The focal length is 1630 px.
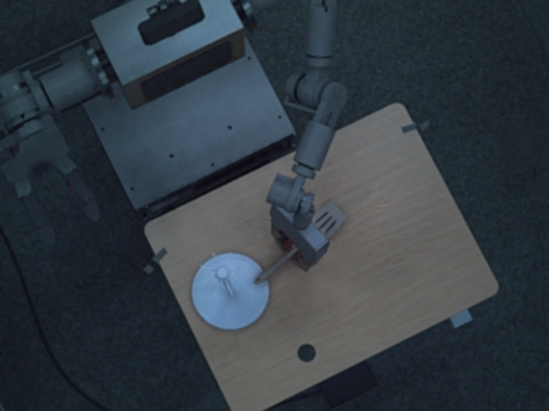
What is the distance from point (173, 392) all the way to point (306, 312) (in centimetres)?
74.7

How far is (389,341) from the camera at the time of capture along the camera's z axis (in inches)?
173.12

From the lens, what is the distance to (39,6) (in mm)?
5226

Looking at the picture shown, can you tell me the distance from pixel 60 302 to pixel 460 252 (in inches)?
51.91

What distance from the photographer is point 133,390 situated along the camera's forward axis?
4.98 m

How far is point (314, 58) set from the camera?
13.097ft

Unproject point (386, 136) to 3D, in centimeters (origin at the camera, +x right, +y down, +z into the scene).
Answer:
(30.9, -19.0, 450.8)

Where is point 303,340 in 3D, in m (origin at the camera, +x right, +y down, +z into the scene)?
(0.077, 0.364, 4.399)

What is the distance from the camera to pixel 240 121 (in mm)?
4722

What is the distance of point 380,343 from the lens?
4396 millimetres

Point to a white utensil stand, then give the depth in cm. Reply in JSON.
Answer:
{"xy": [244, 303], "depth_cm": 440.8}

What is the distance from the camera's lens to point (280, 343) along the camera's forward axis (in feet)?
14.43

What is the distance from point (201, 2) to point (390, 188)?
88.8 centimetres

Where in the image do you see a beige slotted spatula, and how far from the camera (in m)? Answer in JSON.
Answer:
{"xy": [337, 212], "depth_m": 4.442}

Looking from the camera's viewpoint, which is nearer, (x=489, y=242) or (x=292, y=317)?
(x=292, y=317)

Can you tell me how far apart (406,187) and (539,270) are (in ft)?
2.54

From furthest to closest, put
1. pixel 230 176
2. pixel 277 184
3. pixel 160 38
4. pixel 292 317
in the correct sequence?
1. pixel 230 176
2. pixel 292 317
3. pixel 277 184
4. pixel 160 38

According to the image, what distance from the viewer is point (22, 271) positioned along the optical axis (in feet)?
16.59

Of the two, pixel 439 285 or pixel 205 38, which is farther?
pixel 439 285
